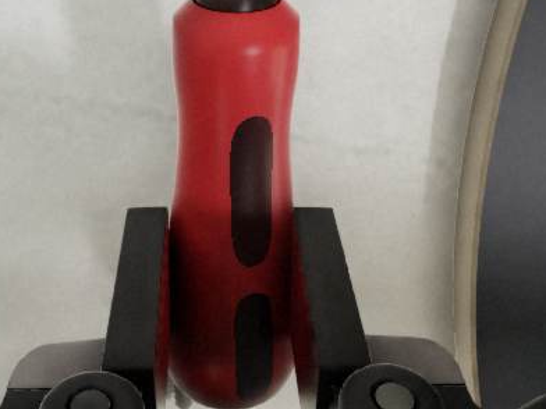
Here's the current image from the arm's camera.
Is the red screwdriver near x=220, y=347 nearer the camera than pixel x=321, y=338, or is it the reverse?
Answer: Pixel x=321, y=338
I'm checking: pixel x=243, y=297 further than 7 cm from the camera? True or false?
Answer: True
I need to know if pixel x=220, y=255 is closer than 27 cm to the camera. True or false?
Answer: True
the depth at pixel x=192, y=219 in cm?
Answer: About 11.7 cm
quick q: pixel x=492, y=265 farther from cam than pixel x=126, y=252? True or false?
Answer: True
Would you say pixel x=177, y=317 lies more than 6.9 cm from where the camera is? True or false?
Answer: True
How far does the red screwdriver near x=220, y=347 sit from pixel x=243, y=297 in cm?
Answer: About 1.1 cm
